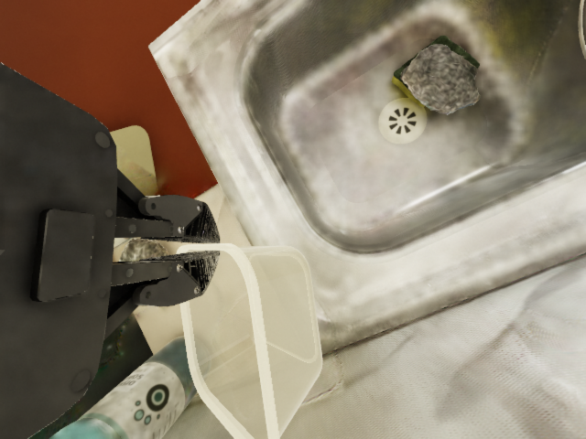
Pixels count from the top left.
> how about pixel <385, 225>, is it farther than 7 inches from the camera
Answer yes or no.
Yes
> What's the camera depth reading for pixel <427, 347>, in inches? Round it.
Maybe 8 inches.
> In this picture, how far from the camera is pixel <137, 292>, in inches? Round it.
4 inches or so.
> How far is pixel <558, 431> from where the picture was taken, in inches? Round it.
The depth is 5 inches.
